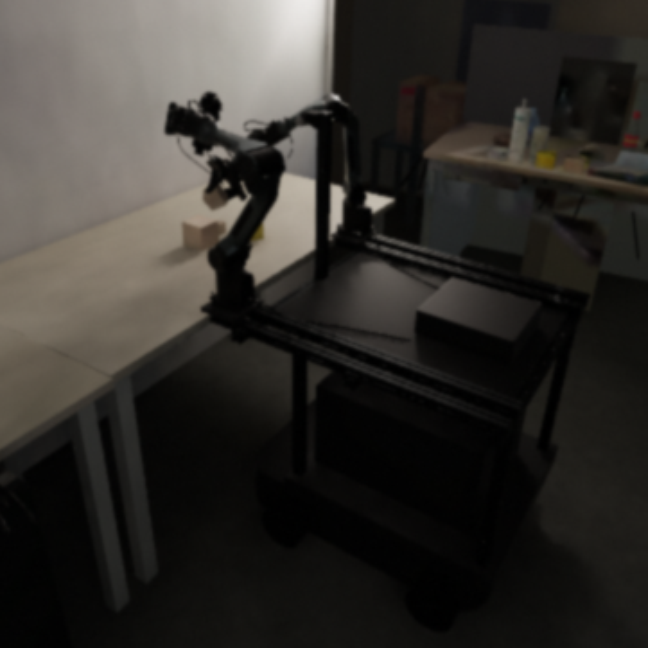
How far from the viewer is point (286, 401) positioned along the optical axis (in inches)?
103.04

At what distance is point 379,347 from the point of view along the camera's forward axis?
1.613 m

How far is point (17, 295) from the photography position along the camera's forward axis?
1.785 meters

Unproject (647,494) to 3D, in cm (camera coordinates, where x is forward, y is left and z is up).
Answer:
(220.5, -110.8, -58.0)

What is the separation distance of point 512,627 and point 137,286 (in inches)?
54.78

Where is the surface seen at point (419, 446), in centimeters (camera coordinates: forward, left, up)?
(170.1, -25.0, -31.5)

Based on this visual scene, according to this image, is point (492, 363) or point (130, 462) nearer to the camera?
point (492, 363)

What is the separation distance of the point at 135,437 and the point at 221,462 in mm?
695

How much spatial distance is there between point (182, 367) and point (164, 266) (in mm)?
935

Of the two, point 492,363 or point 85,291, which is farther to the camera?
point 85,291

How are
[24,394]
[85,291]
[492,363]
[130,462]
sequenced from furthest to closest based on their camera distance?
[85,291]
[130,462]
[492,363]
[24,394]

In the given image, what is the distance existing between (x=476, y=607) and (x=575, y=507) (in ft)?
1.932

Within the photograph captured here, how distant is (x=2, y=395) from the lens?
1.418m

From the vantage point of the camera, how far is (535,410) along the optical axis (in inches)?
101.79

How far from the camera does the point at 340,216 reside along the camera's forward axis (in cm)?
232.3

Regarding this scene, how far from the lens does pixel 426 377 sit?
147.9 centimetres

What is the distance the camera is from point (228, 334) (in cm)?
302.9
